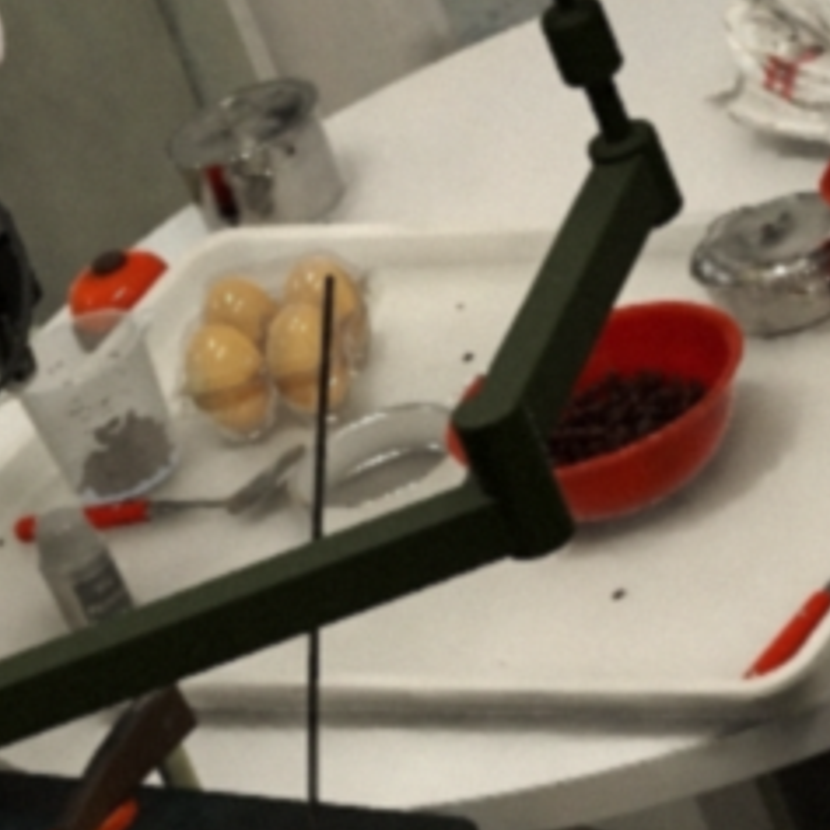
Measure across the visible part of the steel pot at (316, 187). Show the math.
Real span ≈ 8.9 cm
Edge pixels: (199, 218), (335, 158)
Span in pixels = √((335 - 199)² + (218 - 158)²) = 149 px
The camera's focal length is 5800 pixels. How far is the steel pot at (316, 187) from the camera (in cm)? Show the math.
Depth = focal length × real span / span in pixels = 5800 × 8.9 / 149 = 346.4 cm
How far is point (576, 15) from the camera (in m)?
2.215
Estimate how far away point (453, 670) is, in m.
2.941
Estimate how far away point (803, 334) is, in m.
3.106
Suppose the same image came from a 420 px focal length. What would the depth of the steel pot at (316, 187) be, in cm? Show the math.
Depth = focal length × real span / span in pixels = 420 × 8.9 / 149 = 25.1 cm
